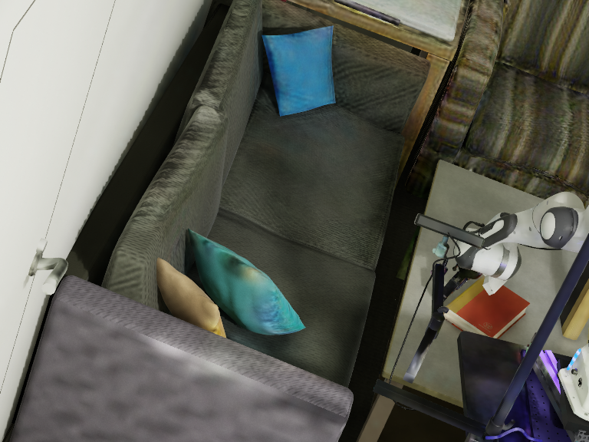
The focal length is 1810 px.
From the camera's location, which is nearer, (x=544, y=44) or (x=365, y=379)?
(x=365, y=379)

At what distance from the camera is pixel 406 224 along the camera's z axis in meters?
6.20

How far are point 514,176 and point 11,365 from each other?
7.874 feet

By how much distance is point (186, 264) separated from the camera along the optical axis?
4.86m

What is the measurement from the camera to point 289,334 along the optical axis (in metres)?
4.85

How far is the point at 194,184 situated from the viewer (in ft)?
15.56

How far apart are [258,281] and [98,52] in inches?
42.62

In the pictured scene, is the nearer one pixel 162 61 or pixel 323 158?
pixel 162 61

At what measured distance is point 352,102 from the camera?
19.295 ft

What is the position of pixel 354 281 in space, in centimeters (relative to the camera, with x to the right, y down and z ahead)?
(17.3, 17.3, 520.1)

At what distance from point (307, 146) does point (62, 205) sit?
66.99 inches

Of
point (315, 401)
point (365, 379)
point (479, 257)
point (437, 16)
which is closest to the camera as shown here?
point (315, 401)

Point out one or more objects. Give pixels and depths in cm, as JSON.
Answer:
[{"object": "yellow pillow", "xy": [183, 293], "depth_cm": 443.8}, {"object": "blue pillow", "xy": [304, 61], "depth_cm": 566.6}, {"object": "teal pillow", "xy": [235, 291], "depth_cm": 463.4}]

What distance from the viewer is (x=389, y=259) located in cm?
601.1

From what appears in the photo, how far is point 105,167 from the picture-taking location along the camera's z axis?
182.98 inches

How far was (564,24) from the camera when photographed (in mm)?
6313

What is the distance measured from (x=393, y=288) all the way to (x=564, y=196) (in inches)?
53.96

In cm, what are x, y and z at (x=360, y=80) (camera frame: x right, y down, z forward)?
(21.1, -45.1, 583.2)
